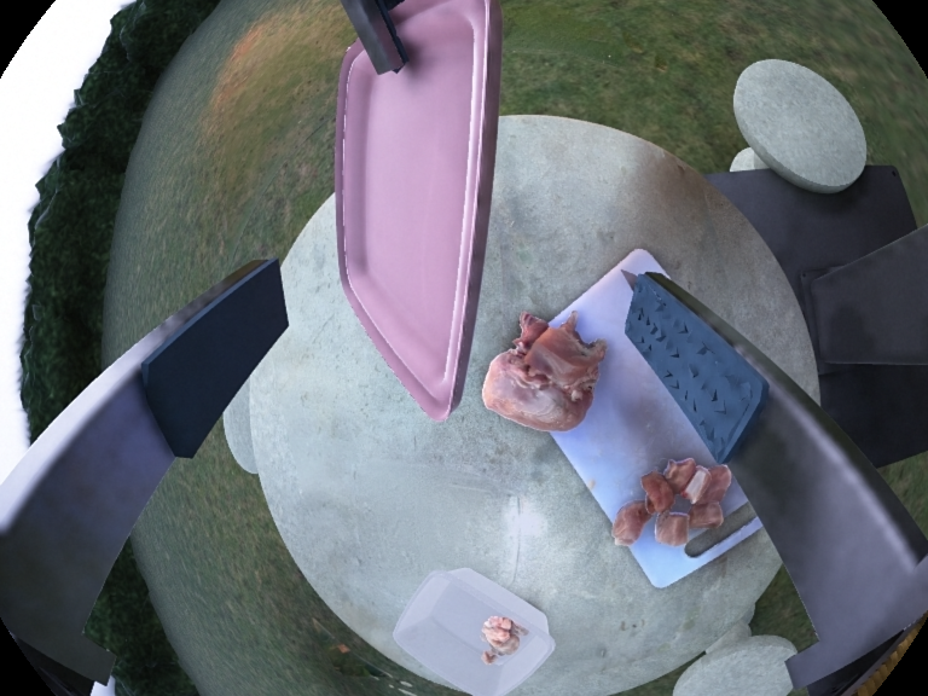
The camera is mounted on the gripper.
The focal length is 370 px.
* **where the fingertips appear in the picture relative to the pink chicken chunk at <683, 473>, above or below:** above
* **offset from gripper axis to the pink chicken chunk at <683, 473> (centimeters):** right: 20.5, down: 20.7
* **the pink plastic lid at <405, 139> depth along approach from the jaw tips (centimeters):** 9.6
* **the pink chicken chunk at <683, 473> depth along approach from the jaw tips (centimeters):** 9.8
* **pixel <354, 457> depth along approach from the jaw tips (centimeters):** 24.7
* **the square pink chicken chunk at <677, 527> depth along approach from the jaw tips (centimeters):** 6.8
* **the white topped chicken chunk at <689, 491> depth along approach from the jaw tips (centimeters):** 8.3
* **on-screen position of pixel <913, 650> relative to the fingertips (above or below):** below
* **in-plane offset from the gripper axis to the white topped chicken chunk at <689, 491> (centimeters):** right: 20.9, down: 21.7
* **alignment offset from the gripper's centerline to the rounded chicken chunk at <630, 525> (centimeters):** right: 16.0, down: 25.9
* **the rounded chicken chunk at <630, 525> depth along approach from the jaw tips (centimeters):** 8.4
